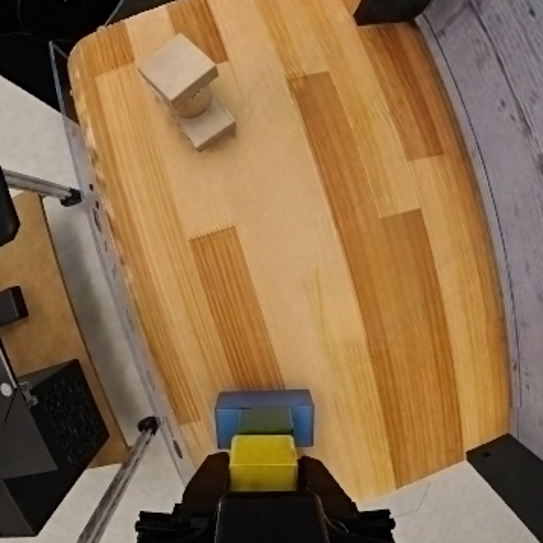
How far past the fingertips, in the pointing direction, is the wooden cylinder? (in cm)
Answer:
5.5
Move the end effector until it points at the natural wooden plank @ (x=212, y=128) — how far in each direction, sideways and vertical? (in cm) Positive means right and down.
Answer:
[-2.9, -17.9]
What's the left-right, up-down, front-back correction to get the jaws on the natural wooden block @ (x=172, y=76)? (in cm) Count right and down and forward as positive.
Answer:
[-4.5, -19.5, +2.7]
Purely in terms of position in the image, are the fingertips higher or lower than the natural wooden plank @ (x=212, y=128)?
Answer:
lower
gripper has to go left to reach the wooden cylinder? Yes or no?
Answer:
yes
